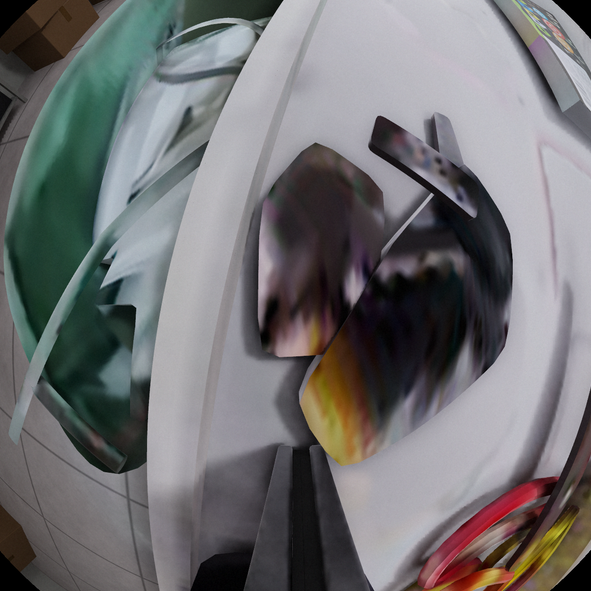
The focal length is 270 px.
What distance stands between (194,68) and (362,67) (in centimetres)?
22.3

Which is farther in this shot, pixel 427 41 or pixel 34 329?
pixel 34 329

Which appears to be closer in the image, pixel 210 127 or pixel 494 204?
pixel 494 204

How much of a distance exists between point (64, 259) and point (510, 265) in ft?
0.91

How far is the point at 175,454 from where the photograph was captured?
0.205 ft

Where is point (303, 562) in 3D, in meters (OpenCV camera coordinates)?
(0.001, 0.045, 0.029)

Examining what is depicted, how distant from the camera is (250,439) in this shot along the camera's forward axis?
0.249ft

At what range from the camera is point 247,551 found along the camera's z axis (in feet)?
0.24

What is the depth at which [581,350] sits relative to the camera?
0.08m

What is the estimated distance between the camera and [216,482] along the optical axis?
0.247 feet

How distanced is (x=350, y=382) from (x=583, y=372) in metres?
0.14

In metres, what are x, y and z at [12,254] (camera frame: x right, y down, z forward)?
(-0.199, -0.029, 0.112)

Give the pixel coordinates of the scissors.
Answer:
(469, 542)

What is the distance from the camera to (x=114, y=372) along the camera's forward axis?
159 mm

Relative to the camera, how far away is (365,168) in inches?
3.08

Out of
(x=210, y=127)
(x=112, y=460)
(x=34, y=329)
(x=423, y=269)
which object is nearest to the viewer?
(x=423, y=269)

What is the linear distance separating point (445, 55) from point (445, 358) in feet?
0.46

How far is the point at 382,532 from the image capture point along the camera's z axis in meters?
0.07
